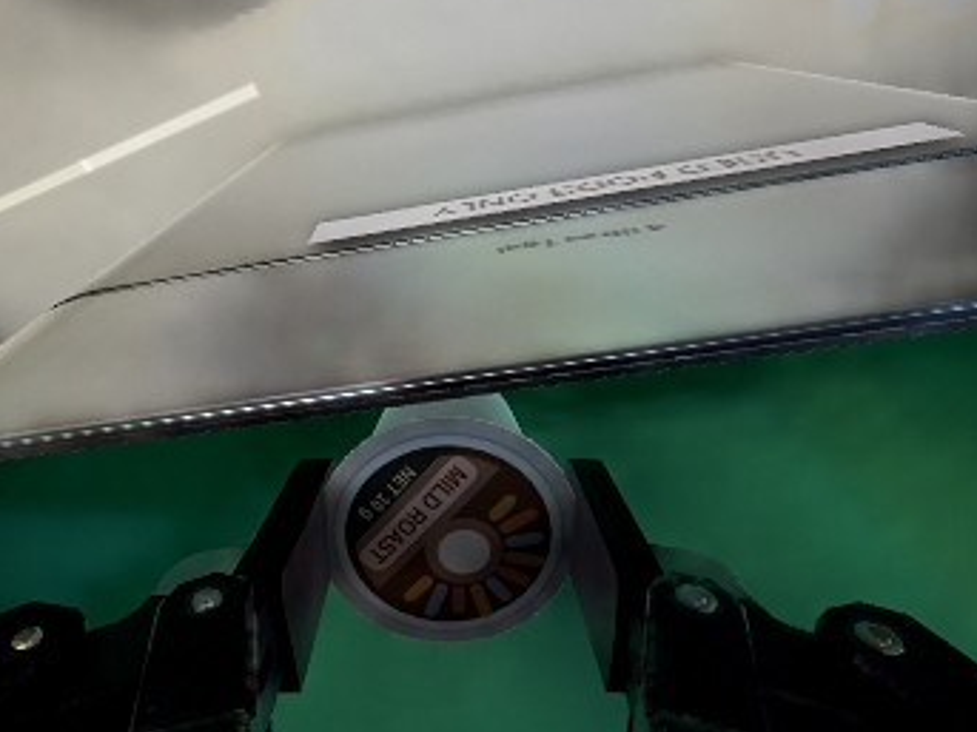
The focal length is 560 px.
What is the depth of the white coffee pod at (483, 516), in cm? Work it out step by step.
Real span ≈ 4.8 cm
Opposite edges: (327, 536), (575, 505)
Span in pixels = √((575 - 327)² + (536 - 505)²) = 250 px
Distance = focal length × real span / span in pixels = 560 × 4.8 / 250 = 10.8 cm
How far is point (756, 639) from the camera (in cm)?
7.2
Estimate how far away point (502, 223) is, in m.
0.100
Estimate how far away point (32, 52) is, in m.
0.231
